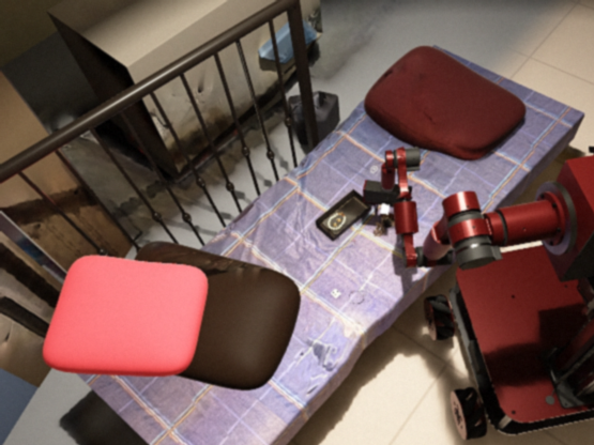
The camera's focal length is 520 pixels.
Which sits further from the lens, the maroon cushion located at <459, 126> or the pinkish-red pillow located at <133, 328>? Tell me briefly. Answer: I'd go with the maroon cushion.
Give me the direct distance from the maroon cushion located at <459, 126> to the pinkish-red pillow located at <133, 328>. Roughly is fine. Tell me briefly. Answer: Approximately 1.3 meters.
How wide does the pinkish-red pillow located at <133, 328> measure? Roughly is fine. Tell me briefly. Answer: 0.4 meters, roughly.
The black box located at <328, 231> — depth? Roughly is fine. Tell me briefly. Answer: 1.9 meters or so.
